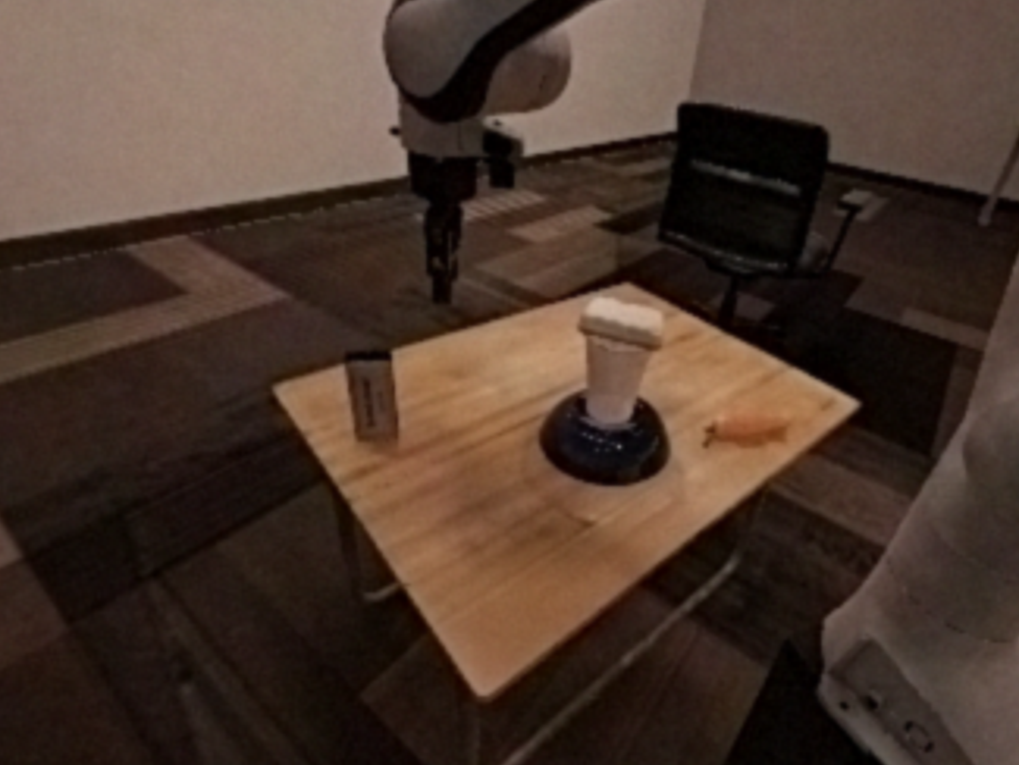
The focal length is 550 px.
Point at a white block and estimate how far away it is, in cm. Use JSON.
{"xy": [609, 324], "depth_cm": 70.5}
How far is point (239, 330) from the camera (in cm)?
193.0
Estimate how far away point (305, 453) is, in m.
1.46
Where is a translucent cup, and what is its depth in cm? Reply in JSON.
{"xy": [612, 358], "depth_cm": 70.4}
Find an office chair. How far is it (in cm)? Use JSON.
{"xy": [735, 202], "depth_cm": 156.3}
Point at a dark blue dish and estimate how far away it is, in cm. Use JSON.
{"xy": [641, 446], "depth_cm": 76.0}
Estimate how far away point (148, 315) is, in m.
1.96
